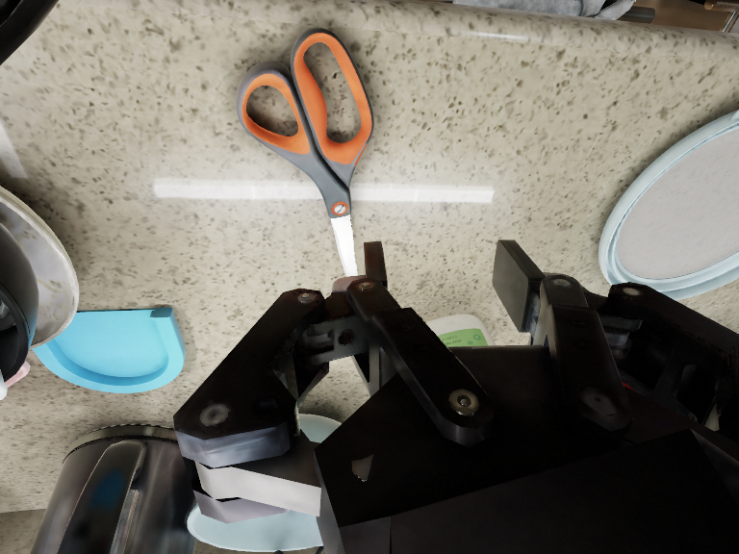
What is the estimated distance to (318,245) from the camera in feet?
1.056

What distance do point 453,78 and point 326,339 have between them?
0.195m

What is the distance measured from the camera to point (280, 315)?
0.115m

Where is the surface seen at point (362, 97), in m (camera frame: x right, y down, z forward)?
(-0.004, -0.102, 0.236)

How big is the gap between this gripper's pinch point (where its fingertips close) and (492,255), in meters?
0.192

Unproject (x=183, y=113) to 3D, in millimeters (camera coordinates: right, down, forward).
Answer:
(-109, -95, 243)

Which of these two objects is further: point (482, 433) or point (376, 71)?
point (376, 71)

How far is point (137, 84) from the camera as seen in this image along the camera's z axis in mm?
230

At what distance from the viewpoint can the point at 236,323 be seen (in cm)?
36.8

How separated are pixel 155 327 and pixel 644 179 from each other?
0.404m

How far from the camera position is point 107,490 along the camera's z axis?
0.346 metres

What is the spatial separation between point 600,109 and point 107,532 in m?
0.474

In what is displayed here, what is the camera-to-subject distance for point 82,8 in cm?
20.4

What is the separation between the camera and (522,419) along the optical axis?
3.25 inches

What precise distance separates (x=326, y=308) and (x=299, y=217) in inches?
7.29

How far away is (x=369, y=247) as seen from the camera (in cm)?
16.3

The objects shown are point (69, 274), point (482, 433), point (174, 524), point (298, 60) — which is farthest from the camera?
point (174, 524)

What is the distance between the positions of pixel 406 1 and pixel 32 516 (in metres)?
0.738

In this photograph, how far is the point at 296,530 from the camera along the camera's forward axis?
1.714 ft

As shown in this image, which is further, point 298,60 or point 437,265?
point 437,265

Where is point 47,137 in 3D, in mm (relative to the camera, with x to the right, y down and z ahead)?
(-187, -81, 242)

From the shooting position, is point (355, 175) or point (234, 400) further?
point (355, 175)

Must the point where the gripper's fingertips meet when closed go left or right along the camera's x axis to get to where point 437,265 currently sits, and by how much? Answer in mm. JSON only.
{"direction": "right", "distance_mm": 29}

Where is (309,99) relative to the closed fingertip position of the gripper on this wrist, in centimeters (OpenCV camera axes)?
(-6.2, -9.1, 5.3)

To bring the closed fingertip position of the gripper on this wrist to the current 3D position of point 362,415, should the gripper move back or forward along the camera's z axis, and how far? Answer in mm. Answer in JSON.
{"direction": "back", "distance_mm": 89}

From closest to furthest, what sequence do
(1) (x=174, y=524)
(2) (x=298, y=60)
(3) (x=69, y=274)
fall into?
(2) (x=298, y=60)
(3) (x=69, y=274)
(1) (x=174, y=524)

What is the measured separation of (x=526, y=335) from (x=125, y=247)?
37.8 cm
